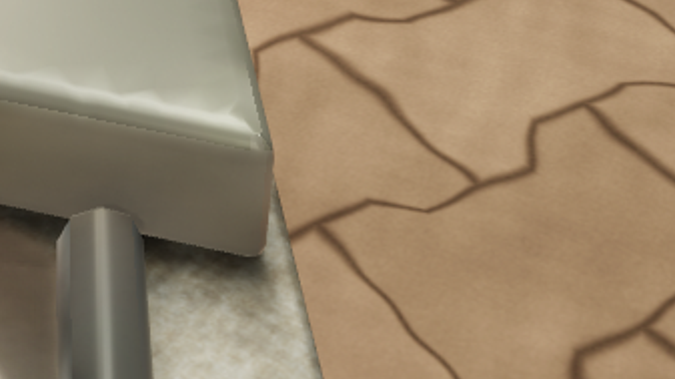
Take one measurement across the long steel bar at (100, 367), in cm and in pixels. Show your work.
Physical size ≈ 2.1 cm
Opposite edges: (58, 368), (152, 367)
Size in the image = √((152 − 58)² + (368 − 367)²) = 94 px
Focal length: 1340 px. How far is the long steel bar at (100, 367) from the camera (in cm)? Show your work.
Depth = focal length × physical size / size in the image = 1340 × 2.1 / 94 = 29.9 cm
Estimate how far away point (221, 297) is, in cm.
34.9
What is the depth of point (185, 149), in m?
0.336
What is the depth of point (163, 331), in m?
0.338
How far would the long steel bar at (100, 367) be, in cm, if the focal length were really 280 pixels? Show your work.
Depth = focal length × physical size / size in the image = 280 × 2.1 / 94 = 6.3 cm
